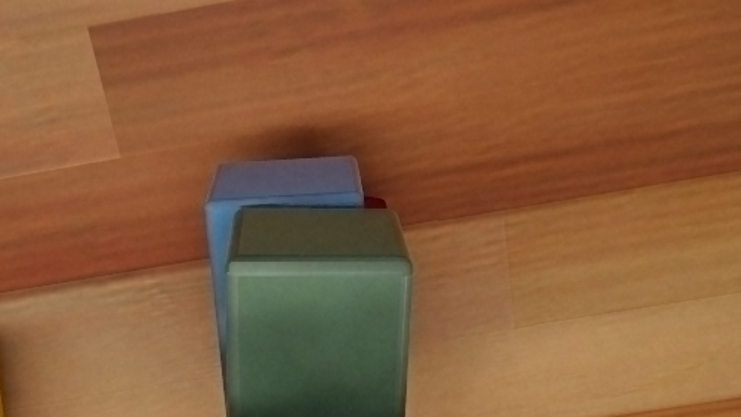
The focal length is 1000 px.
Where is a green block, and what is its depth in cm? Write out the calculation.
Pixel: (281, 271)
Edges: (226, 375), (407, 375)
Size in the image = 407 - 226 = 181 px
Real size ~ 3.0 cm
Depth = focal length * real size / size in the image = 1000 * 3.0 / 181 = 16.6 cm
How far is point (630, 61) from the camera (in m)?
0.23
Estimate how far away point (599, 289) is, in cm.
25.0
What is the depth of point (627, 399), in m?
0.26
